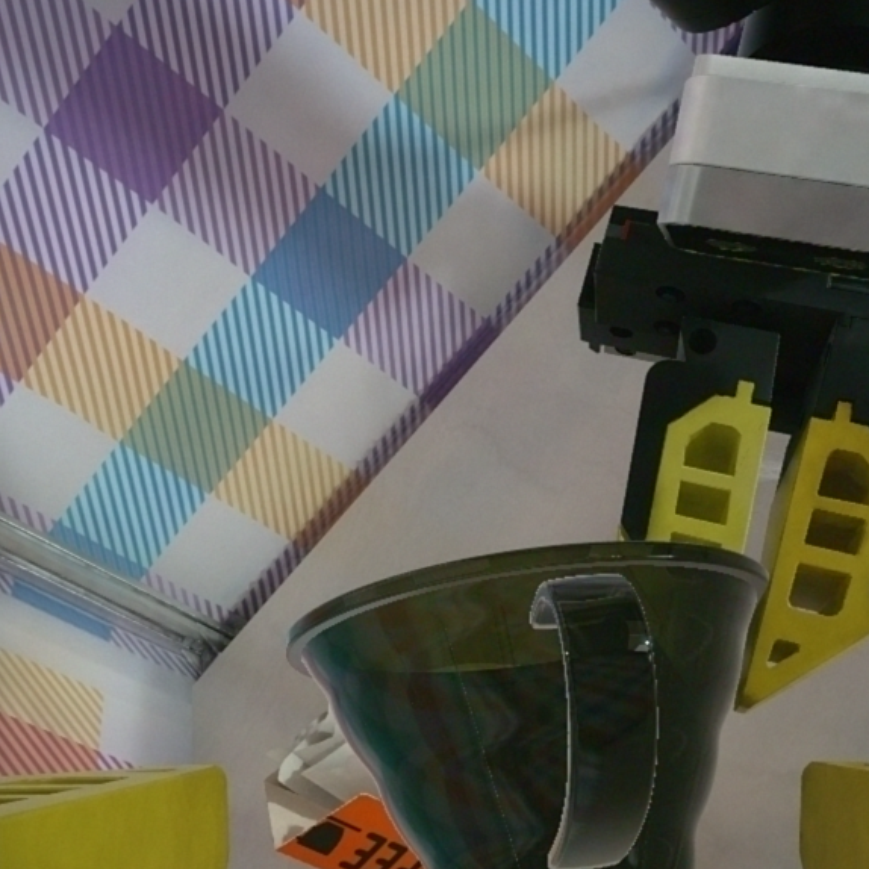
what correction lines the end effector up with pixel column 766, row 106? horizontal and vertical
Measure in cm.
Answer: right by 3.8, up by 9.5
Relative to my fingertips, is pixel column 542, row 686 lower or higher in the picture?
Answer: higher
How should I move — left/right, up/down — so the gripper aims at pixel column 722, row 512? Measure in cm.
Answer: right by 4.8, up by 2.2
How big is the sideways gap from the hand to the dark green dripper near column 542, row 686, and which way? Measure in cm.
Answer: right by 0.6
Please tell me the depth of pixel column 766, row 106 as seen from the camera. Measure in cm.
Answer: 15.1
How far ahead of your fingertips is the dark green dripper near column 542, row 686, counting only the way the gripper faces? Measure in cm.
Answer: 4.8
